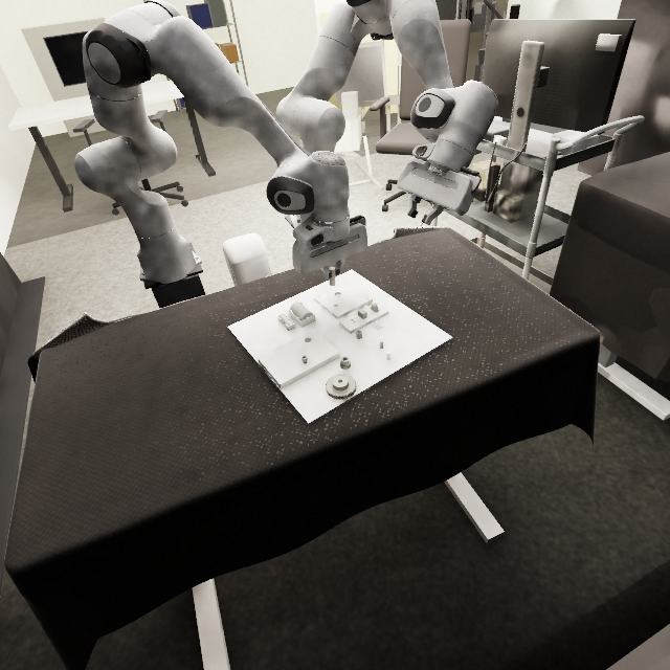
* **farther of pixel column 523, row 209 and the white task board located at column 414, row 335:** pixel column 523, row 209
* **pixel column 474, row 388 camera depth (inches):** 34.5
* **spatial distance the white task board located at column 414, row 335 to pixel column 284, row 123 (inches):** 29.1
* **foreground pick, pixel column 478, row 219 vs pixel column 284, row 123:** pixel column 284, row 123
* **pixel column 506, row 120 distance from lens (inches):** 82.8
* **pixel column 85, row 631 distance from lens (inches):** 32.0
* **pixel column 92, row 74 distance from viewpoint (inches):** 35.3
